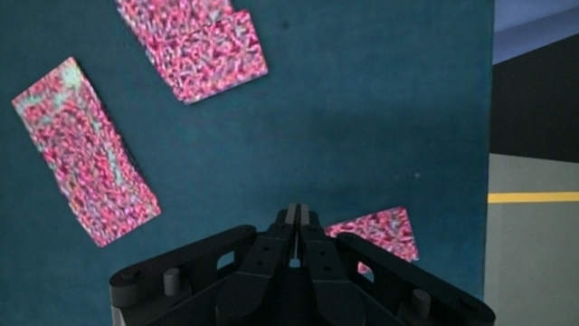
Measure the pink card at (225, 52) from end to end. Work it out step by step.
Physical span ~ 8.6 cm
Edges: (172, 73), (257, 40)
Apparent span = sqrt((257 - 172)**2 + (73 - 40)**2) = 91 px
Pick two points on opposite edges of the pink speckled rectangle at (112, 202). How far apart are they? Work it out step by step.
Physical span ~ 8.3 cm
Edges: (88, 164), (131, 230)
Apparent span = sqrt((131 - 88)**2 + (230 - 164)**2) = 79 px
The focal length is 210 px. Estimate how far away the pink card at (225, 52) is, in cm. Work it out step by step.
Depth = focal length * physical span / apparent span = 210 * 8.6 / 91 = 19.8 cm
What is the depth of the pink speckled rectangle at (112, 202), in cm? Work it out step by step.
Depth = focal length * physical span / apparent span = 210 * 8.3 / 79 = 22.1 cm
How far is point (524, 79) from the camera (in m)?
0.278
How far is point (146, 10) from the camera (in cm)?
18.9
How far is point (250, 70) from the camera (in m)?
0.187
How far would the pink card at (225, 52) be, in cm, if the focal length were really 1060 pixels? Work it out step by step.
Depth = focal length * physical span / apparent span = 1060 * 8.6 / 91 = 100.2 cm
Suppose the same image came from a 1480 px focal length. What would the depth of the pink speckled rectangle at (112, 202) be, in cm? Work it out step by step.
Depth = focal length * physical span / apparent span = 1480 * 8.3 / 79 = 155.5 cm
